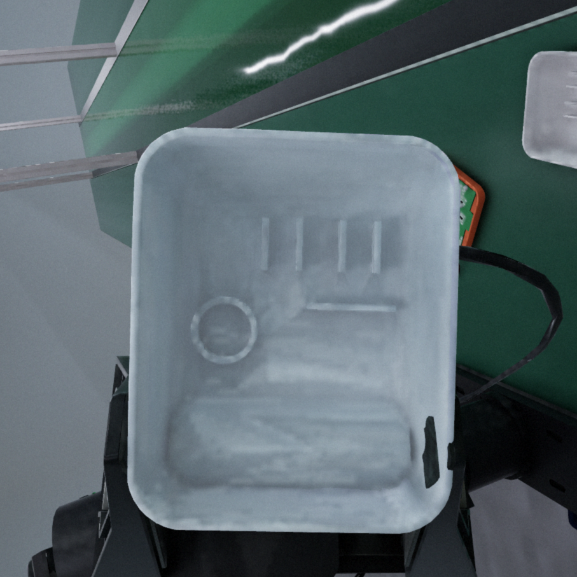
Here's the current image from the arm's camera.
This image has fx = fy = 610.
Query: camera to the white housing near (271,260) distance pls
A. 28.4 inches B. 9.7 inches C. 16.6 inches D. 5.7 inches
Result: D
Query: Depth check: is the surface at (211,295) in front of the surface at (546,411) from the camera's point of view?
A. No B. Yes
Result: B
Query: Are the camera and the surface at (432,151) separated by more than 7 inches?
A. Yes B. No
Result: B
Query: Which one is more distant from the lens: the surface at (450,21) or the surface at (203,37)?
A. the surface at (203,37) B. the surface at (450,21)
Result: A
